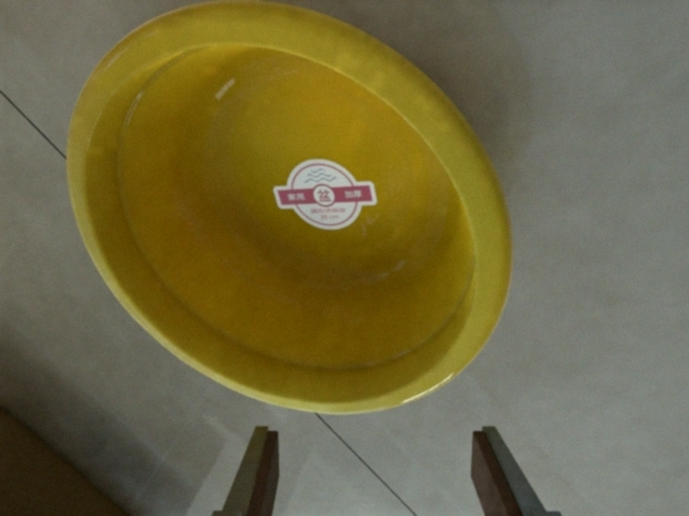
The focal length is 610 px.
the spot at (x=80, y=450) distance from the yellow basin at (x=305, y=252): 54.4 centimetres
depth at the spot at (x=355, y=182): 48.0 centimetres
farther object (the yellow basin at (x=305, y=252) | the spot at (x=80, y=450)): the spot at (x=80, y=450)
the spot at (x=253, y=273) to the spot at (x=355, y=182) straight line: 12.7 centimetres
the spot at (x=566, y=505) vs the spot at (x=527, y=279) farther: the spot at (x=566, y=505)
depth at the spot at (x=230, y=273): 52.3 centimetres
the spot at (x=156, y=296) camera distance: 47.7 centimetres
